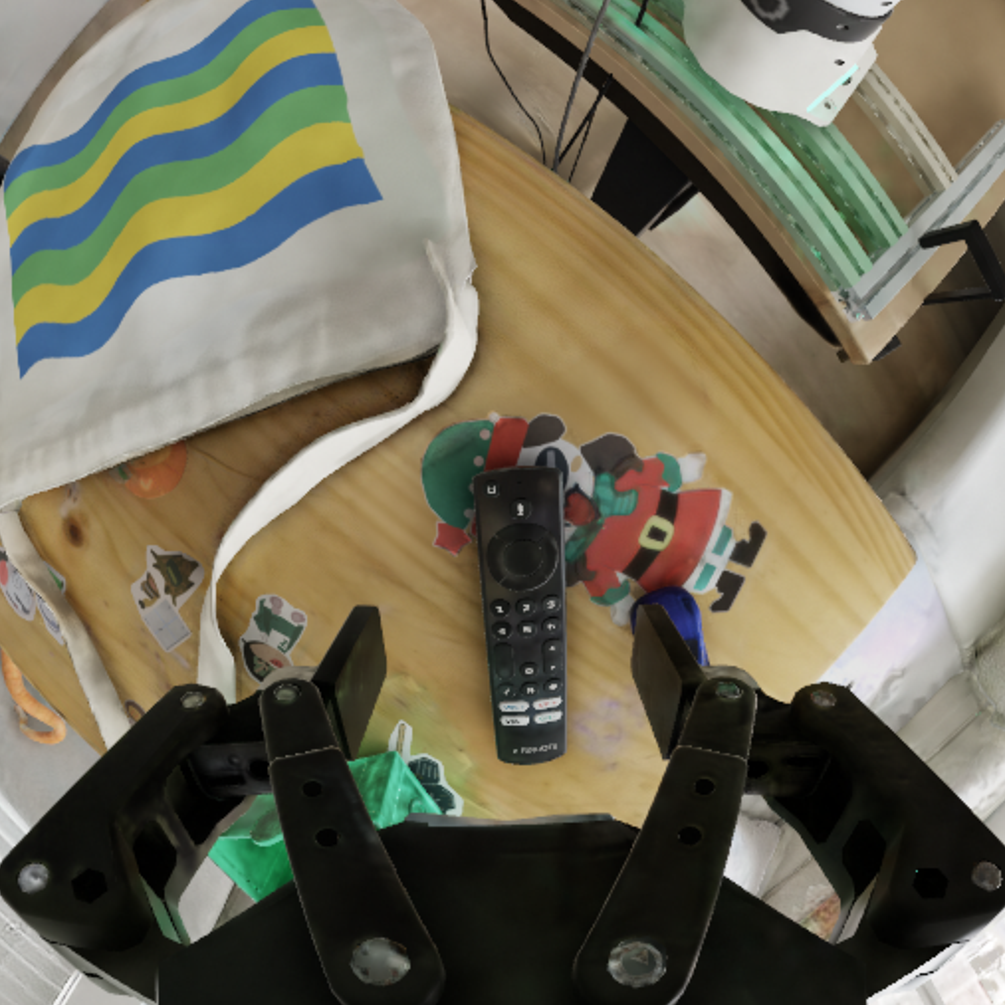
<question>Can I get the width of the black remote control, in millimetres?</question>
<answer>The true width of the black remote control is 36 mm.</answer>
<question>Could you estimate how far the black remote control is from the camera, in millimetres?</question>
<answer>Relative to the camera, the black remote control sits at a depth of 227 mm.</answer>
